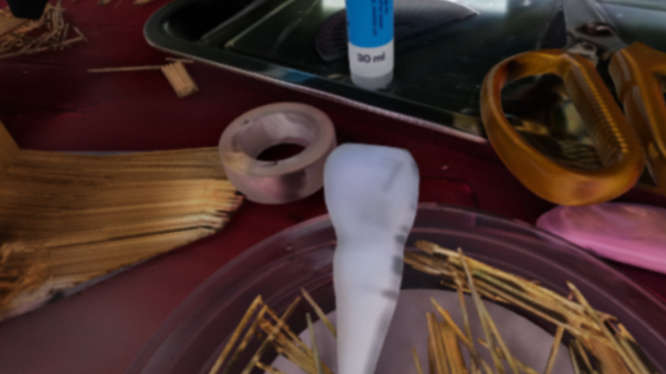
<question>Determine the physical width of the white bottle at column 354, row 178. Round it.</question>
<answer>1 inch wide.</answer>
<question>what is distance of the protractor at column 427, row 18 to the camera
Round it.</question>
<answer>Estimated at 11 inches.</answer>
